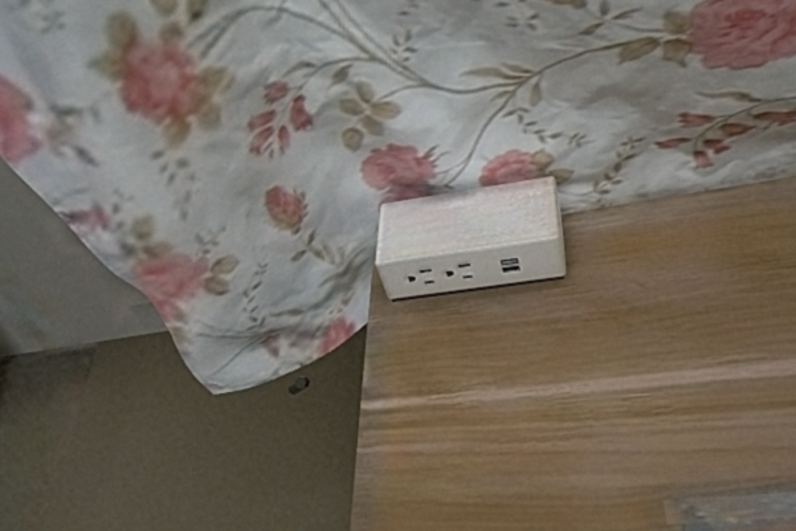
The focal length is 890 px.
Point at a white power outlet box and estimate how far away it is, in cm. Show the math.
Pixel: (493, 252)
Opposite edges: (376, 253), (561, 226)
Apparent size = sqrt((561 - 376)**2 + (253 - 226)**2) = 187 px
Physical size ~ 14.1 cm
Depth = focal length * physical size / apparent size = 890 * 14.1 / 187 = 67.1 cm
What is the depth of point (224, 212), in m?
0.669
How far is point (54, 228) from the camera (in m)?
1.843
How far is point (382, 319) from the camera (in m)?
0.717
